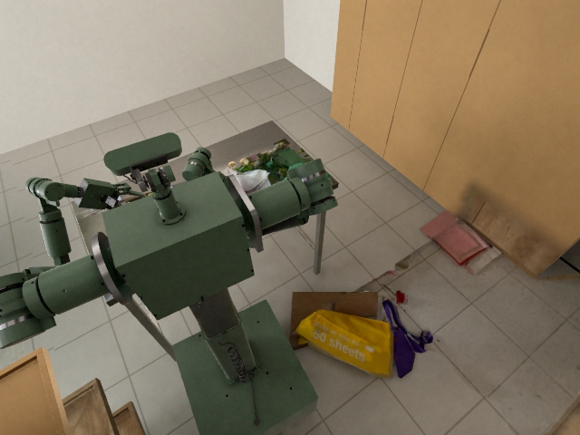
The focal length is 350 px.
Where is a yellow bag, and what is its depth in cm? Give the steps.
Position in the image: (372, 358)
Endpoints: (295, 331), (393, 352)
Size in pixels = sqrt((393 - 295)**2 + (352 - 331)**2) = 100 px
Physical size ~ 56.5 cm
Distance from the camera = focal length * physical size / size in pixels = 350 * 56.5 / 100 = 197.8 cm
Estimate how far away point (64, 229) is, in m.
1.065
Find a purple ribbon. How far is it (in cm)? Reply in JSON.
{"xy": [404, 362], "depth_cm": 198.1}
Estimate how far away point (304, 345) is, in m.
2.051
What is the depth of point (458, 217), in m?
2.654
